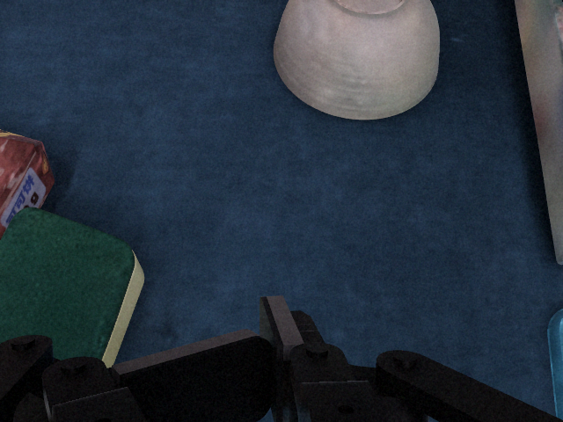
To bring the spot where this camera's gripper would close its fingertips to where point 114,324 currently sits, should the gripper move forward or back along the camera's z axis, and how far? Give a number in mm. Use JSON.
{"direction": "forward", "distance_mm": 88}

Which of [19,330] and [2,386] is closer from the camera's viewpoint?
[2,386]

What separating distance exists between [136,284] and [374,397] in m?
0.198

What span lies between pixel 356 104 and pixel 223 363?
0.238 m

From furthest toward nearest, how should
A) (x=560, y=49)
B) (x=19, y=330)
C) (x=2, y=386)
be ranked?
(x=560, y=49) > (x=19, y=330) > (x=2, y=386)

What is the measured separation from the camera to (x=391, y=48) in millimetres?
304

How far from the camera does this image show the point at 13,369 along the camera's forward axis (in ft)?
0.343

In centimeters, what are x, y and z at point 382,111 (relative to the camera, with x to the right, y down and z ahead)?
(6.5, -6.4, 32.9)

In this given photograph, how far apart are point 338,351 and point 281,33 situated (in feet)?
0.872

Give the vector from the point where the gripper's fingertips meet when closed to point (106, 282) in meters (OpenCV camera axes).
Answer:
(-0.081, -0.002, 0.093)

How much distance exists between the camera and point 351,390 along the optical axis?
0.289 feet

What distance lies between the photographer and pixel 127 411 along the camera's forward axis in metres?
0.081

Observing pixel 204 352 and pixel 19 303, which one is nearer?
pixel 204 352

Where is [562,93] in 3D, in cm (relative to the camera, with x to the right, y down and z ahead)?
(16.7, -7.0, 30.2)

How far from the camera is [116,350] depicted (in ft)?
0.831

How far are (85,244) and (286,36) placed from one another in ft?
0.589

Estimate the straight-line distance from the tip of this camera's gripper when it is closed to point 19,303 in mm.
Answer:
148

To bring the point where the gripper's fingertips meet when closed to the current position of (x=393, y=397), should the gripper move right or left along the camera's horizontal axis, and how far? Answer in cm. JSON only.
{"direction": "right", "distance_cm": 2.6}

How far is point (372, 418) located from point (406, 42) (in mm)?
270

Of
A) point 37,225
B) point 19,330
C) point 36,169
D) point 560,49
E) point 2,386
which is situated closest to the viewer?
point 2,386

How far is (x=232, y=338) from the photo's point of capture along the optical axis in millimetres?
122

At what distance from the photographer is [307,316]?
0.481ft

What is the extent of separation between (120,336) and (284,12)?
8.87 inches

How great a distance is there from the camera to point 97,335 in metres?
0.232

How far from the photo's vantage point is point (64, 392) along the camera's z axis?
0.096 metres

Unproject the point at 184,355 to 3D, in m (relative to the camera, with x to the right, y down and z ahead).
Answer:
(-0.022, 0.032, 0.114)

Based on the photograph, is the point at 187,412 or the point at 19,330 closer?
the point at 187,412
